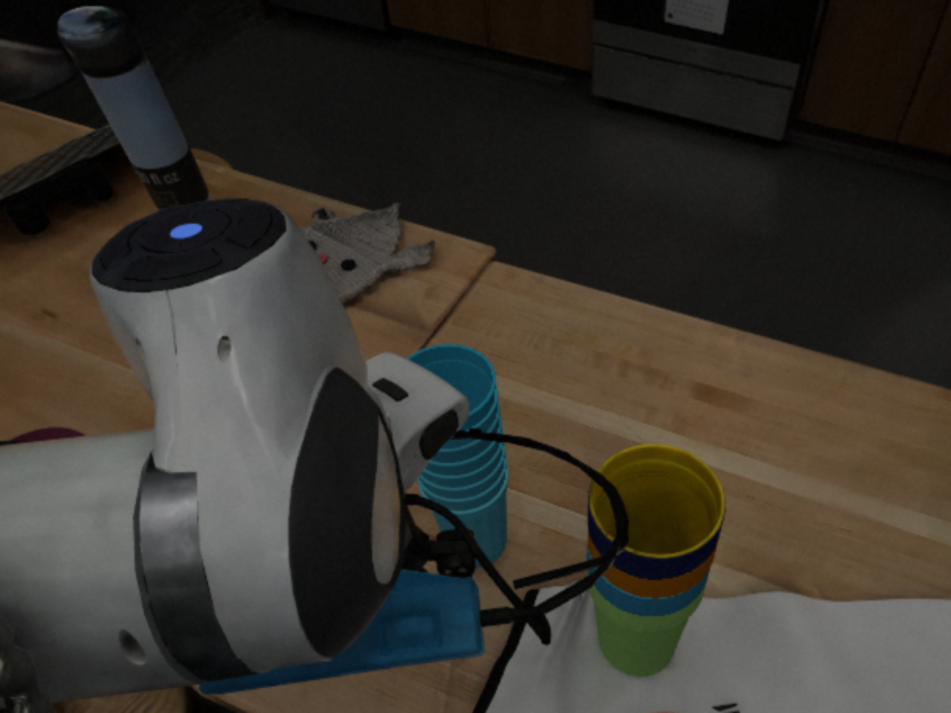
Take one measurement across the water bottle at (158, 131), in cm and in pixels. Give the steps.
True span: about 6.9 cm
Edges: (123, 149), (178, 122)
Span in pixels = sqrt((178 - 123)^2 + (149 - 122)^2) = 61 px
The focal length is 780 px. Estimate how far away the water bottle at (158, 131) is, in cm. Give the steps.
Distance = focal length * true span / span in pixels = 780 * 6.9 / 61 = 88.2 cm
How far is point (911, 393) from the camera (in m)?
0.85
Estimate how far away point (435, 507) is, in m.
0.43
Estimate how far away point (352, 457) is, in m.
0.28
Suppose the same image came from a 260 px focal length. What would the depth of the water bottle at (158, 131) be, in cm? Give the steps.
Distance = focal length * true span / span in pixels = 260 * 6.9 / 61 = 29.4 cm
